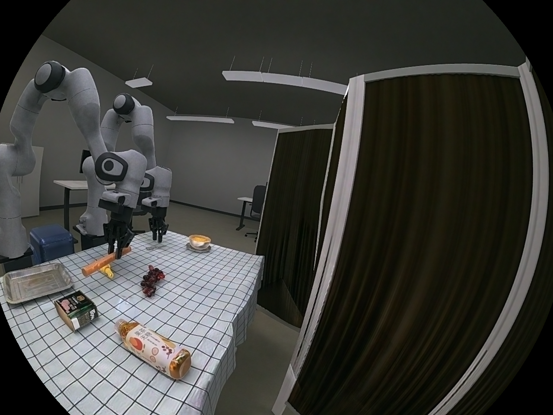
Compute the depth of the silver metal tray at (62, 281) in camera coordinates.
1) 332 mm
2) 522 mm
1
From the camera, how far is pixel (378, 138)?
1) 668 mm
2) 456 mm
2
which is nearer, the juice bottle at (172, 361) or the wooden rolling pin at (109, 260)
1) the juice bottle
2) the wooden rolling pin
1
